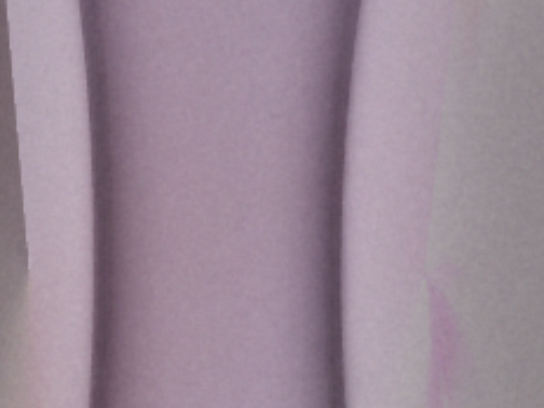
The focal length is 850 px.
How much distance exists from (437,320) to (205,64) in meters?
0.028

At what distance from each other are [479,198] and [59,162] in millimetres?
24

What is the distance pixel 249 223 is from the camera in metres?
0.063

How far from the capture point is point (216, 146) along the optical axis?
61 mm

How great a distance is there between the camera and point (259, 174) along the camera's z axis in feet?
0.204

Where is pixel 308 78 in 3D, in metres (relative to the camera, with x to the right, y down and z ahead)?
(0.002, -0.009, 0.060)

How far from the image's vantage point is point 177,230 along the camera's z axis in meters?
0.062

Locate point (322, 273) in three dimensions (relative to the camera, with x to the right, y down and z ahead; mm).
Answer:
(4, 5, 63)

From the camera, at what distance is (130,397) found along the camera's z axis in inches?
2.35

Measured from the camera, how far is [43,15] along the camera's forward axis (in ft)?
0.137

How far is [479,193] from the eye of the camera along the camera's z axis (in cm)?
3.2

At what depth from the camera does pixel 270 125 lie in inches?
2.41

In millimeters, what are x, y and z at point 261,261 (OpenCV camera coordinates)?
(-1, 4, 63)

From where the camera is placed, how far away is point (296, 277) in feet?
0.207
